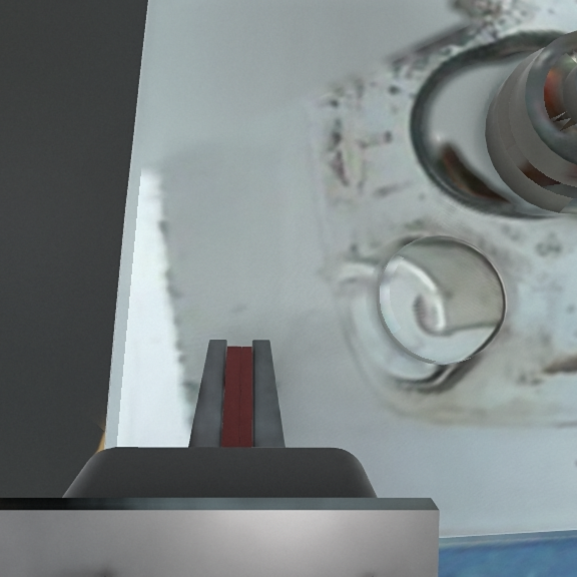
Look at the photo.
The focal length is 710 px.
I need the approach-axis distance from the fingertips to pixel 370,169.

Approx. 4.9cm

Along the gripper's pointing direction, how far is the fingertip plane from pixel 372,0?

Approx. 7.7cm

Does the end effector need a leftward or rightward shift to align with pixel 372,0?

Right

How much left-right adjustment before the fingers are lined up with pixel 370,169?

Right 3.1cm

